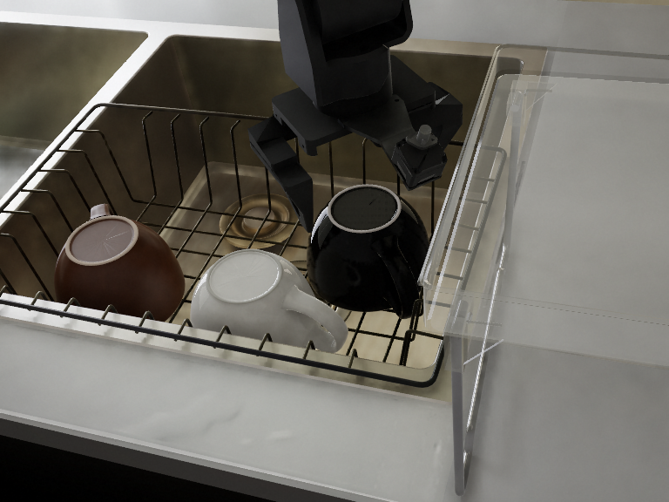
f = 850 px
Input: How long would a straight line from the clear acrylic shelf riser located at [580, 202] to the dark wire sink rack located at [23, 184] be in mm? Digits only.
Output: 485
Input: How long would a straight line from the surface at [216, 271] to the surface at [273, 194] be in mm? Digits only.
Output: 310
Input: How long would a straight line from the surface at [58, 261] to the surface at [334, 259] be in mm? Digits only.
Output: 222
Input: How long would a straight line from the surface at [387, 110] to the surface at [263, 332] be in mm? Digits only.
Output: 181
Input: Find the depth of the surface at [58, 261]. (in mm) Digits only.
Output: 676
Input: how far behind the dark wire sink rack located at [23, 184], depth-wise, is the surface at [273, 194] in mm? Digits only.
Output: 219
